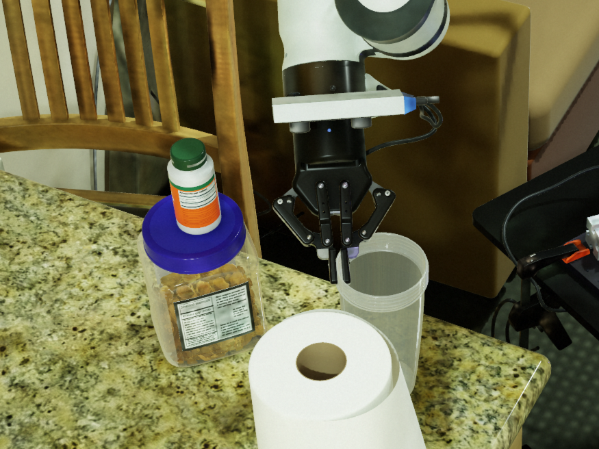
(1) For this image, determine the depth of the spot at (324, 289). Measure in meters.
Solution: 2.02 m
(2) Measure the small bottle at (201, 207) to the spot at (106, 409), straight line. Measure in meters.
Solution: 0.27 m
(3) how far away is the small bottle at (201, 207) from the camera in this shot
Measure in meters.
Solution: 1.82 m
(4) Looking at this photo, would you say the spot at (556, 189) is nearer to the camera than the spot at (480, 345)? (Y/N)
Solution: N
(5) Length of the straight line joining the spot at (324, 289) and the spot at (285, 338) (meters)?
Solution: 0.44 m
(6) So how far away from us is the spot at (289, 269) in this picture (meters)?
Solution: 2.05 m
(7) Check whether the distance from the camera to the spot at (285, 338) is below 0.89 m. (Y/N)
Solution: N
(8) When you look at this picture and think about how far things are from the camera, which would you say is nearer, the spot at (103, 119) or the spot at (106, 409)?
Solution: The spot at (106, 409)
